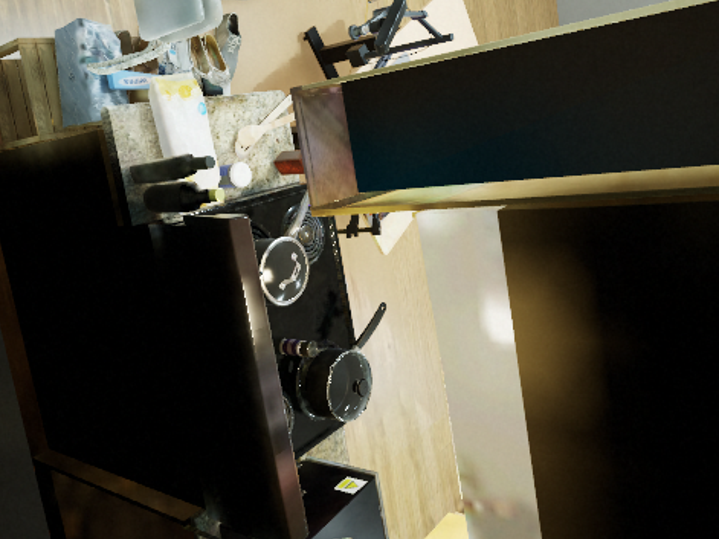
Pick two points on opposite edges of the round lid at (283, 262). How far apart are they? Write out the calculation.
True span ≈ 17.6 cm
Edge pixels: (283, 237), (283, 305)
Span in pixels = 305 - 237 = 68 px
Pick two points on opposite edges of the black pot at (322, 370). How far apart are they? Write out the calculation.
True span ≈ 19.6 cm
Edge pixels: (321, 416), (330, 348)
Span in pixels = √((330 - 321)² + (416 - 348)²) = 69 px
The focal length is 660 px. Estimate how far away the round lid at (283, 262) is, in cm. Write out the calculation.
Distance from the camera = focal length · true span / span in pixels = 660 · 17.6 / 68 = 170.8 cm
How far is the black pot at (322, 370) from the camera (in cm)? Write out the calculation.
Distance from the camera = focal length · true span / span in pixels = 660 · 19.6 / 69 = 187.5 cm
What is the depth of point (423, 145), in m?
1.051
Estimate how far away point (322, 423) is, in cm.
199.4
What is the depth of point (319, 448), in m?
2.056
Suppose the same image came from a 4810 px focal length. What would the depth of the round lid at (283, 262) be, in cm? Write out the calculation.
Distance from the camera = focal length · true span / span in pixels = 4810 · 17.6 / 68 = 1244.9 cm
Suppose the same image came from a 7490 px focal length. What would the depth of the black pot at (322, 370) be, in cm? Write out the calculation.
Distance from the camera = focal length · true span / span in pixels = 7490 · 19.6 / 69 = 2127.6 cm
